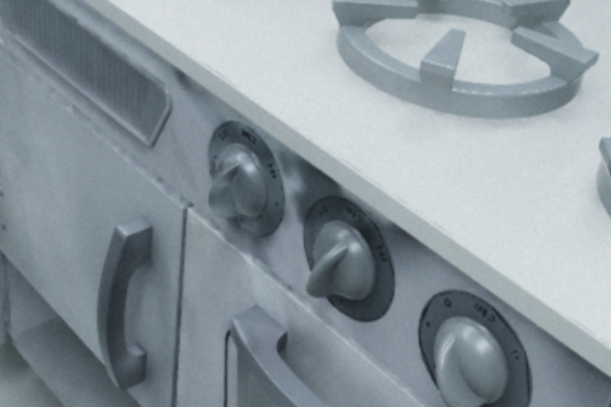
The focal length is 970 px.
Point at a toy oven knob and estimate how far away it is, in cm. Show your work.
Position in the image: (462, 388)
Edge pixels: (453, 317), (482, 406)
Size in pixels = √((482 - 453)² + (406 - 317)²) = 94 px
Real size ≈ 3.6 cm
Depth = focal length × real size / size in pixels = 970 × 3.6 / 94 = 37.1 cm
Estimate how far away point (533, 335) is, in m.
0.363
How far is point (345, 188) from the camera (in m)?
0.419
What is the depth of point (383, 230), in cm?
40.9
